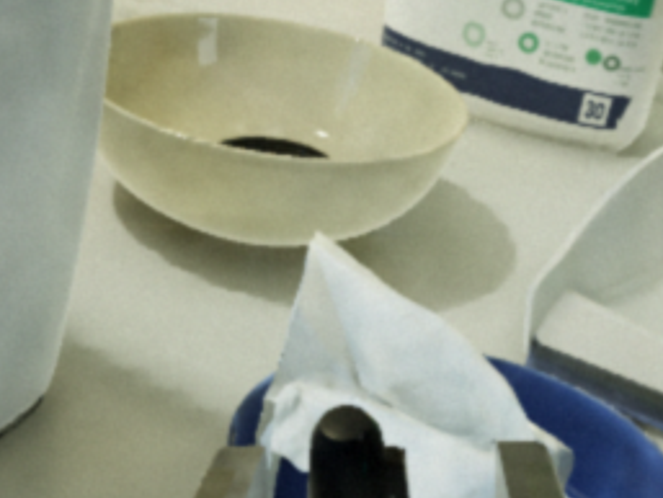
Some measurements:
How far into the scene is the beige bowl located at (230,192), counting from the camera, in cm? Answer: 48.4 cm
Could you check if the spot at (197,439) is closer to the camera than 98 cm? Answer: Yes
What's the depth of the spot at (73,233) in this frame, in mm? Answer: 387 mm
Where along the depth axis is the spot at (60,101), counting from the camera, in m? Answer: 0.353 m
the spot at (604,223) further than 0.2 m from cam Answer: Yes
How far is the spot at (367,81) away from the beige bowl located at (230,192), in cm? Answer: 12.9 cm
